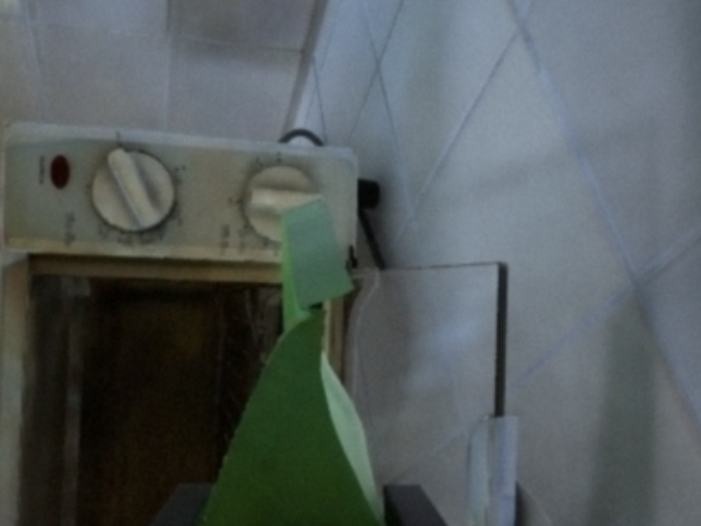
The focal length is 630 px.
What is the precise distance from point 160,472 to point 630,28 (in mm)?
474

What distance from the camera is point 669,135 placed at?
0.555 feet

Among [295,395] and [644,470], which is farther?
[644,470]

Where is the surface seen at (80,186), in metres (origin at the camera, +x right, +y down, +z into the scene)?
(-0.133, -0.038, 0.303)

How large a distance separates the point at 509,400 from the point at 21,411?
0.744 ft

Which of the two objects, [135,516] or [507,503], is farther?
[135,516]

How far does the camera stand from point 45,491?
1.232ft

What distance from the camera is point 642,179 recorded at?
0.583 feet

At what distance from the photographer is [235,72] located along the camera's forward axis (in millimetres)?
561

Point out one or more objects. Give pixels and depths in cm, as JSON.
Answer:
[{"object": "green snack pack", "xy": [293, 429], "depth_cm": 9.4}]

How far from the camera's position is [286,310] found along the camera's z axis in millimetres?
169

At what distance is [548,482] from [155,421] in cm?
38.7

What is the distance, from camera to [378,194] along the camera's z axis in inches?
14.59

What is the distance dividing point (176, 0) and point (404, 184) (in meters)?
0.280

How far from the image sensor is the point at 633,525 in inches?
6.88

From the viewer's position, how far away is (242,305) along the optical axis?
21.39 inches

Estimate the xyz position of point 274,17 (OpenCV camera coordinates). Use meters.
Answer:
(-0.063, -0.201, 0.521)
